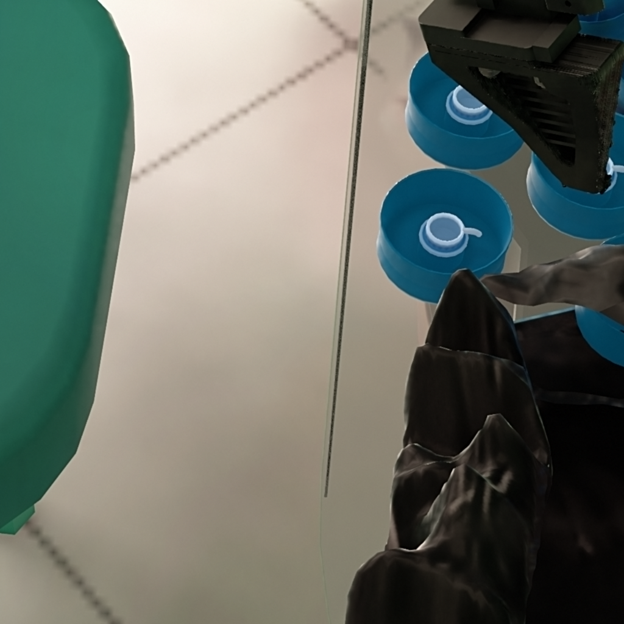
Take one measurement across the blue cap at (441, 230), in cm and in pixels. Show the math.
Real size ≈ 6.0 cm
Opposite edges: (379, 261), (504, 199)
Size in the image = √((504 − 379)² + (261 − 199)²) = 140 px
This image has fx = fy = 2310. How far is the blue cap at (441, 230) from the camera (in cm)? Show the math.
Depth = focal length × real size ÷ size in the image = 2310 × 6.0 ÷ 140 = 99.0 cm
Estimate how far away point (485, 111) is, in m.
1.026
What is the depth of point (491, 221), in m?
1.002
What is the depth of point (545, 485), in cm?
86.6
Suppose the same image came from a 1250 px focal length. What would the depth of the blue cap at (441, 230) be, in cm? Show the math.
Depth = focal length × real size ÷ size in the image = 1250 × 6.0 ÷ 140 = 53.6 cm
